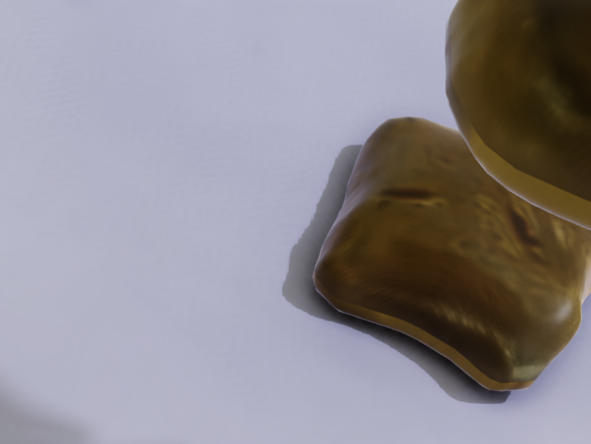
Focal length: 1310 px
What depth does the camera see pixel (x=519, y=121) at? A rough figure will do.
Answer:
7 inches
Report the point-to-point distance between pixel (x=519, y=121) and pixel (x=393, y=159). A rough figure will do.
Answer:
6 inches
Need depth of pixel (x=393, y=159) from the camera. A rough figure will do.
Answer:
13 inches
